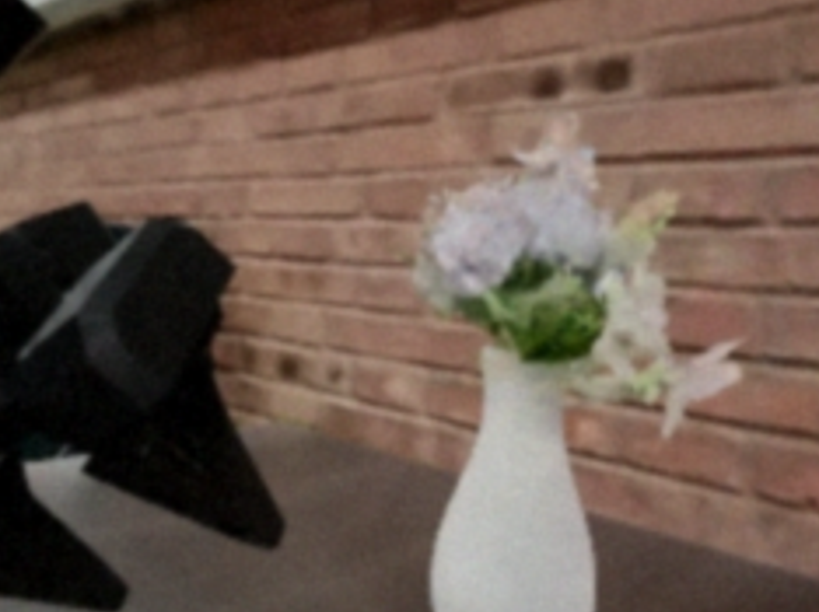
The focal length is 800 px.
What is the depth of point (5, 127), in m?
1.94
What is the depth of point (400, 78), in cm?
101.9
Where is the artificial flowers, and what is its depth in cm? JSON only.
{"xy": [551, 225], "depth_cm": 41.4}
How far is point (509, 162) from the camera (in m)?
0.91
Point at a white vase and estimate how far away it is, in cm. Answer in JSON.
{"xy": [533, 592], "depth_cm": 48.3}
